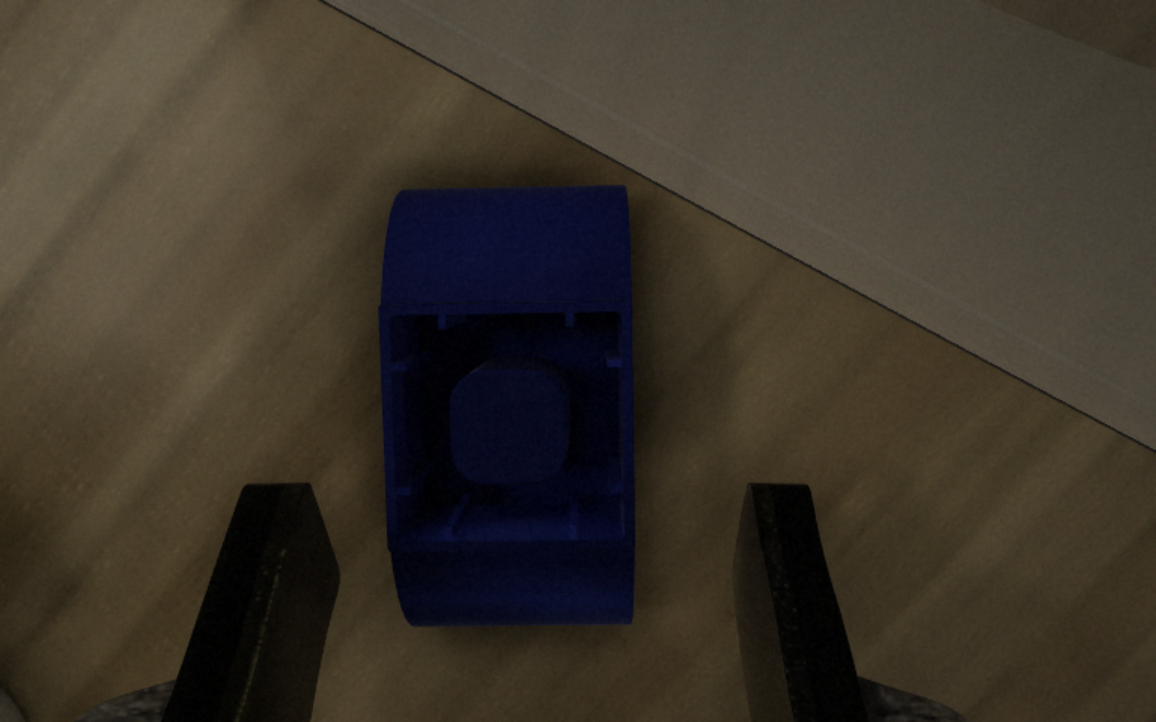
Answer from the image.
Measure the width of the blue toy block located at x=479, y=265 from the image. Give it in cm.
Just about 3.2 centimetres.
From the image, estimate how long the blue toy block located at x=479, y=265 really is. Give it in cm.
About 6.0 centimetres, I think.
